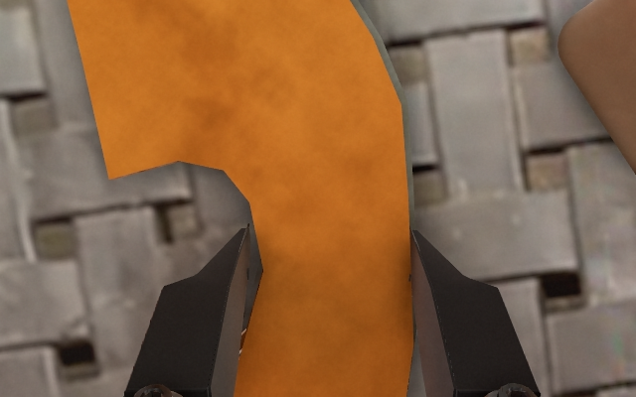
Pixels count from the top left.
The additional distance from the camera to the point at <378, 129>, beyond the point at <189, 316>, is 0.033 metres.
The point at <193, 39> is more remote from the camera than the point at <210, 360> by 0.042 metres.
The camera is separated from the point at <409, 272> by 0.140 metres.
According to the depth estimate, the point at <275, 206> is 0.139 metres from the camera.
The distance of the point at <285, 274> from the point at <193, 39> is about 0.057 metres.
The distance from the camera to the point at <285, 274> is 0.140 metres.
